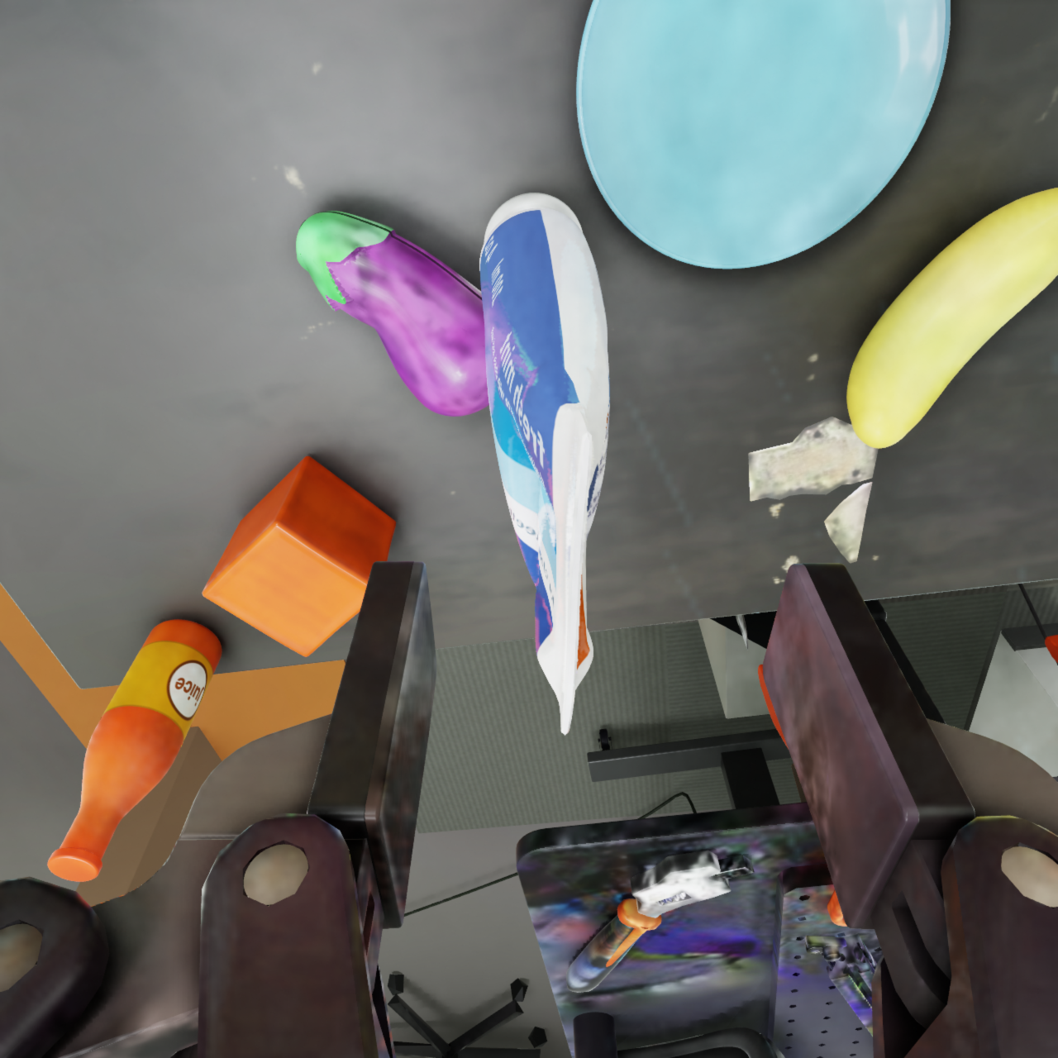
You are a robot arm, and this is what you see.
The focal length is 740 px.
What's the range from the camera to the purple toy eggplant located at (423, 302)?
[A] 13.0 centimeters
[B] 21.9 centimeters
[B]
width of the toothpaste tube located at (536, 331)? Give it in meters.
0.019 meters
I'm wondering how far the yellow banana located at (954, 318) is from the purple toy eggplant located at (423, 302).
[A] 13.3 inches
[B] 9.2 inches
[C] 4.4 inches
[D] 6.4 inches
[D]
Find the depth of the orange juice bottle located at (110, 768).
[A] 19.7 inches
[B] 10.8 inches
[B]
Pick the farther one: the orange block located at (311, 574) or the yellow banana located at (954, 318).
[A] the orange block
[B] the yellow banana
[A]
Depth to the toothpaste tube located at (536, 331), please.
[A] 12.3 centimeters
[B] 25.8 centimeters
[A]
